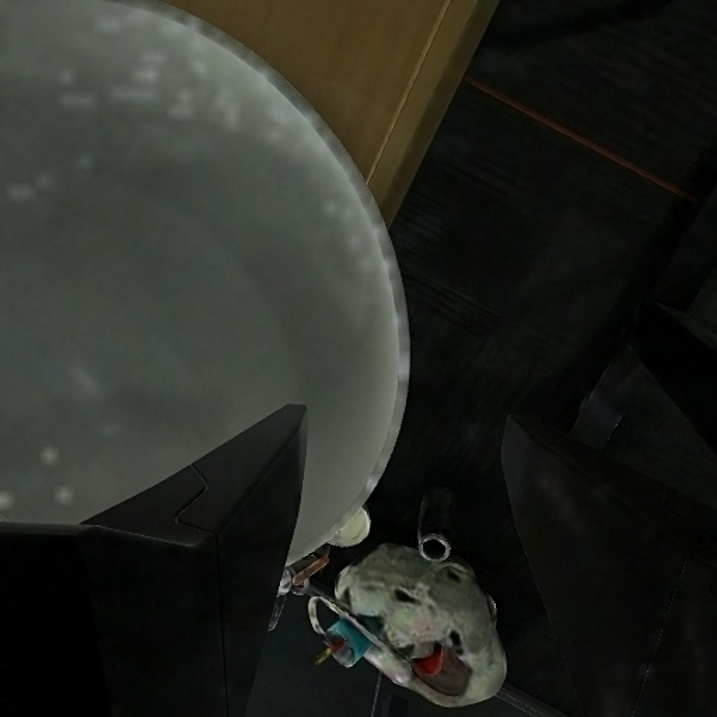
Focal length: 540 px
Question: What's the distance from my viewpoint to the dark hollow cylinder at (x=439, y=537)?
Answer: Maybe 1.026 metres.

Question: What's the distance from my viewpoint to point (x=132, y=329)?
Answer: Maybe 0.220 metres.

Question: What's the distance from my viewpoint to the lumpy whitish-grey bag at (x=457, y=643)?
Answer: Maybe 1.093 metres.

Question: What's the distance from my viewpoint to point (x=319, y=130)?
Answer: Maybe 0.114 metres.

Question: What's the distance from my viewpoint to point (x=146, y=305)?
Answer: Maybe 0.216 metres.

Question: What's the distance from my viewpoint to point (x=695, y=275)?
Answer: Maybe 0.865 metres.

